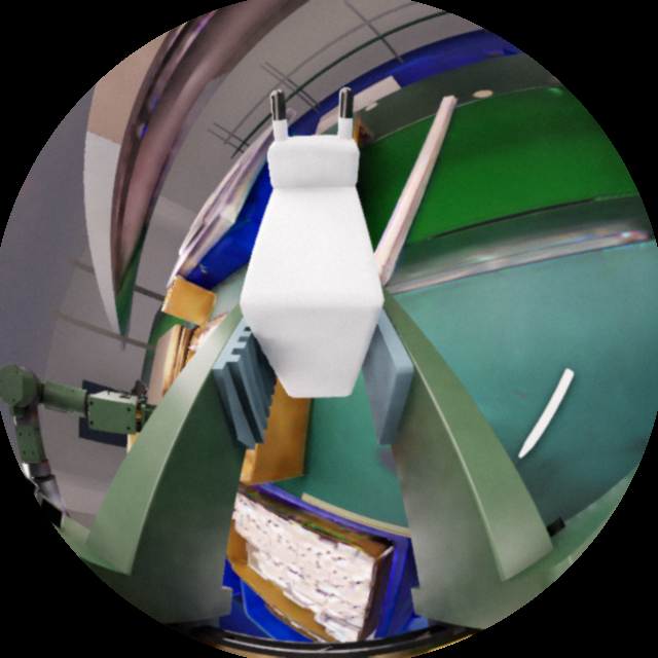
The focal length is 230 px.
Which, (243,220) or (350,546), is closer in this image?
(350,546)

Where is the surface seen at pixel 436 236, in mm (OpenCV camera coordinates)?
(140, -120, 266)

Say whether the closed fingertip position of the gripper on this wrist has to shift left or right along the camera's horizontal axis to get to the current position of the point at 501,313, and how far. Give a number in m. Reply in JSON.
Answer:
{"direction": "right", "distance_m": 0.179}

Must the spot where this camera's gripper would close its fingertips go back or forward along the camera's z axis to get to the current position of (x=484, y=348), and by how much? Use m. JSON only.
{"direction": "forward", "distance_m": 0.116}

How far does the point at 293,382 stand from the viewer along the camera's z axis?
0.072 meters

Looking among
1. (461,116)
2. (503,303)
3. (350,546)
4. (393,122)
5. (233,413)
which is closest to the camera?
(233,413)

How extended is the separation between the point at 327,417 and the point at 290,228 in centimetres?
29.0

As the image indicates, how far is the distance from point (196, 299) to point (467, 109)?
2.405ft

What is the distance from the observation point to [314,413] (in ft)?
1.044

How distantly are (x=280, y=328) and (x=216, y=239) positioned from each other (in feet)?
1.232

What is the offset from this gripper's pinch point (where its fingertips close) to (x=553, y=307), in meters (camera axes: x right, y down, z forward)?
(0.223, -0.015, 0.072)

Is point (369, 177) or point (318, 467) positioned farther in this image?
point (369, 177)

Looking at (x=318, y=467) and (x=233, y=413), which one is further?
(x=318, y=467)

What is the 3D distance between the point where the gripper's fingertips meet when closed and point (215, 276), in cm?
49.4

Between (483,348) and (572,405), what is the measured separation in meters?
0.112

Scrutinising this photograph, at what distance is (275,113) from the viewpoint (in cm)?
4.2

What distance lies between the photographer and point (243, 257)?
1.333ft

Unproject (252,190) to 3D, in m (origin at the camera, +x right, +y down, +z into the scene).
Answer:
(-0.152, -0.274, 0.389)

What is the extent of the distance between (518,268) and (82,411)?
0.592 metres

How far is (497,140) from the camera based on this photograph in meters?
0.220

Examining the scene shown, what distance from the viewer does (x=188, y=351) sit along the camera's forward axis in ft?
1.788

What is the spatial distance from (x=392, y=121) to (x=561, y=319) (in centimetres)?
59.1

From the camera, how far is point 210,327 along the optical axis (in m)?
0.489

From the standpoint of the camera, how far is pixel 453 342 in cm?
22.0

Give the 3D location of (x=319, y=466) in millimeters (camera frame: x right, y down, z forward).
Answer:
(-13, 189, 283)

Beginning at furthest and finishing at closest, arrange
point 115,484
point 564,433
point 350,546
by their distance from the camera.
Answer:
point 350,546 > point 564,433 > point 115,484

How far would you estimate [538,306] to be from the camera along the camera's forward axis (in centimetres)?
16.5
